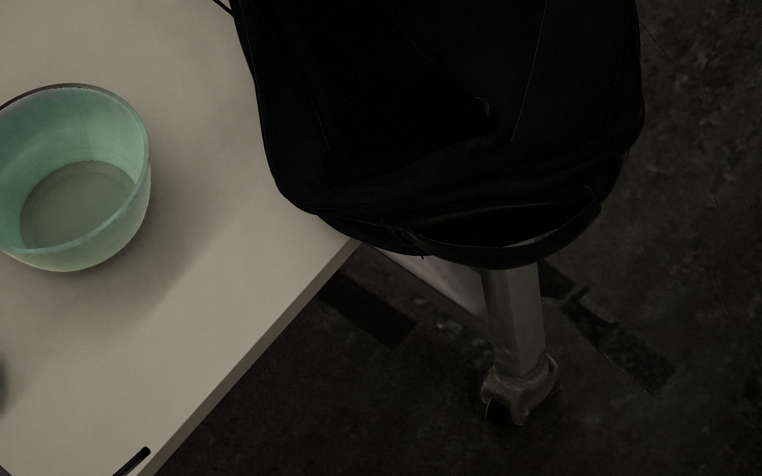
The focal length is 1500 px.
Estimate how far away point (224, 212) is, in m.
1.257
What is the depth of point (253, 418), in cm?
203.2
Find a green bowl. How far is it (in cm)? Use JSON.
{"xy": [68, 143], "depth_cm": 129.0}
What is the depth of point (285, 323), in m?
1.220
